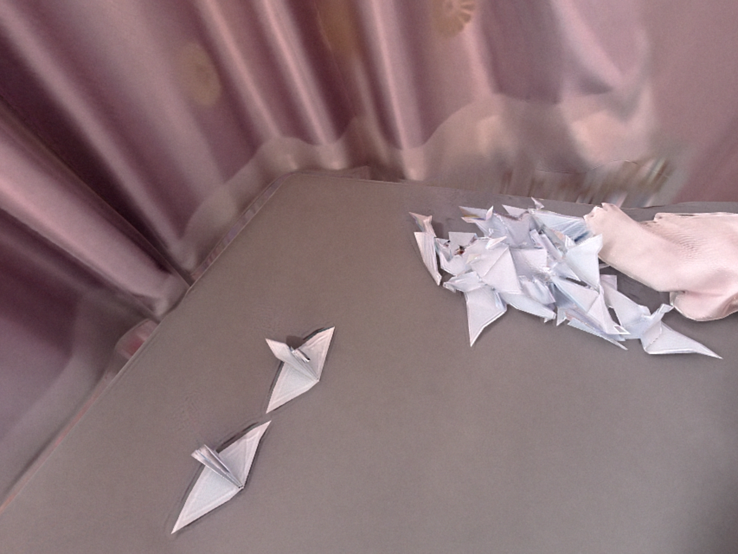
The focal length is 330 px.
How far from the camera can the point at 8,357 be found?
28.8 centimetres

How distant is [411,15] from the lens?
37.1 cm

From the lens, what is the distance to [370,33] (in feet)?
1.242

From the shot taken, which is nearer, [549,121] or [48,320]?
[48,320]

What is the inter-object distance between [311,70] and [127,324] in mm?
403

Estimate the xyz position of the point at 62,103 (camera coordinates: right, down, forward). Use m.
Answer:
(-0.263, -0.150, 0.296)

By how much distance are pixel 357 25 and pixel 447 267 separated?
0.996 ft

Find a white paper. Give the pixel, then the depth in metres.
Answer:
(475, 250), 0.337 metres

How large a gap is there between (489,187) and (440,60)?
267 mm

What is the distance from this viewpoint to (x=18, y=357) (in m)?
0.295

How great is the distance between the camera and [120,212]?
1.293ft

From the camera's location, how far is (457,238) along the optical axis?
0.383 m

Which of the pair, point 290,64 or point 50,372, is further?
point 290,64

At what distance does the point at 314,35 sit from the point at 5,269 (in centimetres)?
42.6

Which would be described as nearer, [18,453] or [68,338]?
[18,453]

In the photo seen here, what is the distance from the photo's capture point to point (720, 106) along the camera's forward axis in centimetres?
39.7

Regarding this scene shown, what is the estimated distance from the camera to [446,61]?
0.446 m

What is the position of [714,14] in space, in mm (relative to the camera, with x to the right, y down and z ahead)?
(407, -309, 368)
